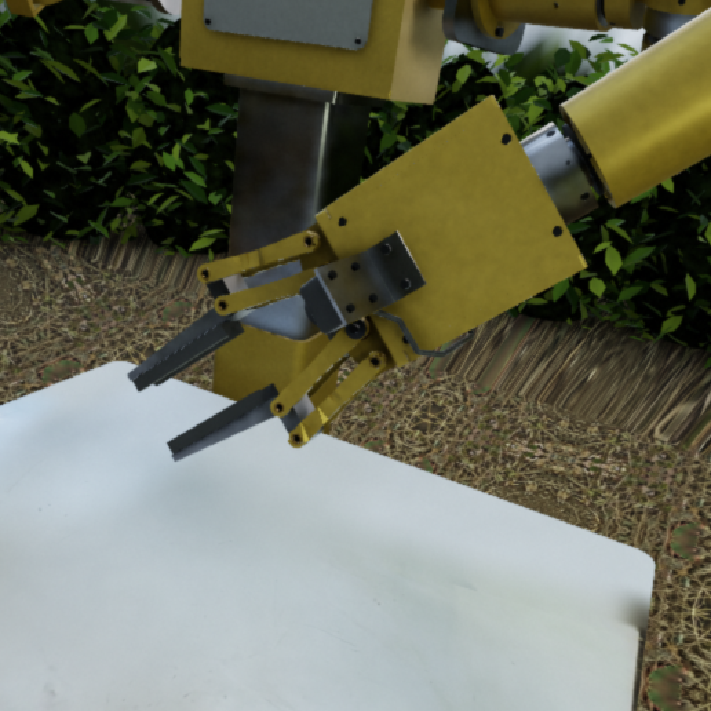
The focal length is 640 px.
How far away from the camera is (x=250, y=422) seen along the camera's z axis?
1.115 feet

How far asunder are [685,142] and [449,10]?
0.532m

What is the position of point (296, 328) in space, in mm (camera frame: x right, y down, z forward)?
(-85, -39, 930)

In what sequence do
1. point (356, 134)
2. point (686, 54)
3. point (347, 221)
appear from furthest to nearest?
point (356, 134), point (347, 221), point (686, 54)

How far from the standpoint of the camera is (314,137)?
831mm

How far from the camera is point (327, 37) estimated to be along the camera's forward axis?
0.770 m

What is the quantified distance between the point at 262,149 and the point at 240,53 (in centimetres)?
11.8

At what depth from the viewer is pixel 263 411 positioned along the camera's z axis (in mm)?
336

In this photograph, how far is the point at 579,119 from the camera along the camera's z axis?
261mm

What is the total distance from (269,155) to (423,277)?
25.03 inches

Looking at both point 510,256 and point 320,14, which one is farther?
point 320,14

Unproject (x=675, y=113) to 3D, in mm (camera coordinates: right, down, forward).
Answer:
(121, -91, 248)

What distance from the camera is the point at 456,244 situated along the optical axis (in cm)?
28.4

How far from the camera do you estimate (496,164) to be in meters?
0.275

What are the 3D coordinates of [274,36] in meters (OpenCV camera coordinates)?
(-0.099, -0.390, 0.796)

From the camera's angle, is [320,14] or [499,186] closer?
[499,186]

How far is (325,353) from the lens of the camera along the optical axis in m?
0.316

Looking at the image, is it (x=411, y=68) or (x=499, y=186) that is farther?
(x=411, y=68)

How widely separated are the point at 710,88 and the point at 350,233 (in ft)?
0.493

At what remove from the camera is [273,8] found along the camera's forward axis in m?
0.786

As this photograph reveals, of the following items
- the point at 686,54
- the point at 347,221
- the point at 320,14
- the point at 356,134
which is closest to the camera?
the point at 686,54

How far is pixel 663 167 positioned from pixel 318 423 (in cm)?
18.9

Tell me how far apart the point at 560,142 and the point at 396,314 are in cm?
9.9
